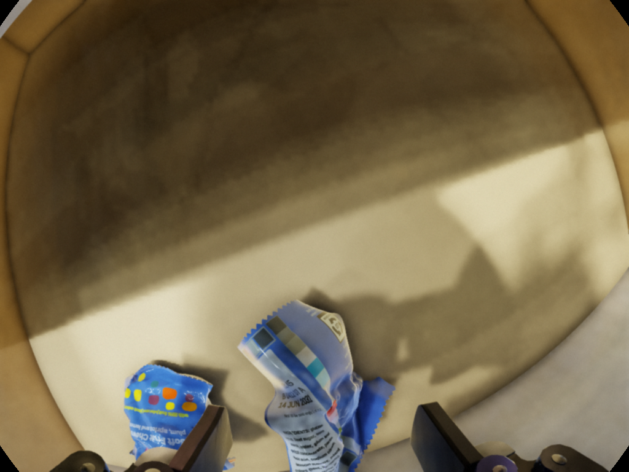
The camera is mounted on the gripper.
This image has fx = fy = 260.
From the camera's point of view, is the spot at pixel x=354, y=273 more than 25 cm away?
no
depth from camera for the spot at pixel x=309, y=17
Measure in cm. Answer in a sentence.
The distance from the camera to the spot at pixel x=309, y=17 comes out to 11.4 cm.
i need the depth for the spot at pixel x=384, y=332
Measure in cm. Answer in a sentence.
Seen from the camera, the spot at pixel x=384, y=332 lies at a depth of 11.0 cm.
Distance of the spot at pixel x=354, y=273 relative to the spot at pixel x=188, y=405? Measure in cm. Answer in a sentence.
Measured in 3D, the distance from the spot at pixel x=188, y=405 to the spot at pixel x=354, y=273 is 10.6 cm.
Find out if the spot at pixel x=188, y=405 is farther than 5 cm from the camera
yes
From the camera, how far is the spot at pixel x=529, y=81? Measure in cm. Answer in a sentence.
The distance from the camera to the spot at pixel x=529, y=81 comes out to 11.2 cm.
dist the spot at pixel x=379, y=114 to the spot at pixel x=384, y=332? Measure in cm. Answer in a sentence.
The straight-line distance between the spot at pixel x=379, y=114 and the spot at pixel x=384, y=332 is 10.2 cm.
